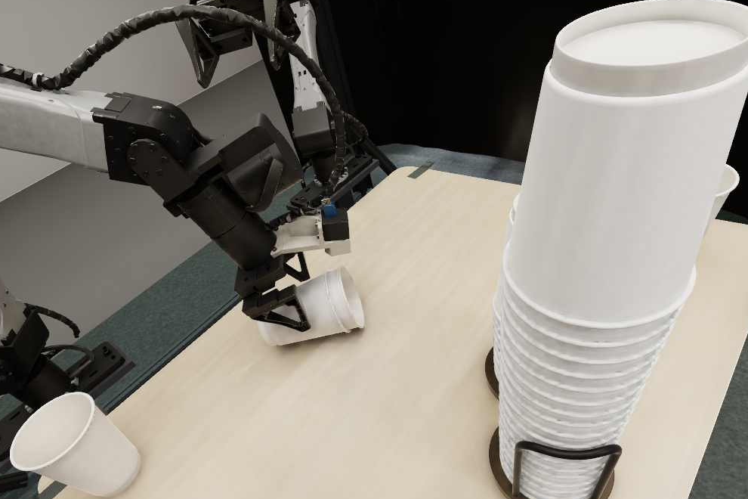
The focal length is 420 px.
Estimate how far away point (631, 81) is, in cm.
13.2
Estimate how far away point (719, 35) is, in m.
0.145
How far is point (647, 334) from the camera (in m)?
0.201
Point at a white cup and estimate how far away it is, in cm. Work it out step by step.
Position in the image: (347, 310)
Edge pixels: (335, 269), (355, 328)
Span in the image = √((355 − 335)² + (328 − 269)²) = 62 px
Actual span ≈ 8.1 cm
Distance from the camera = focal length × actual span / span in the image = 420 × 8.1 / 62 = 54.9 cm
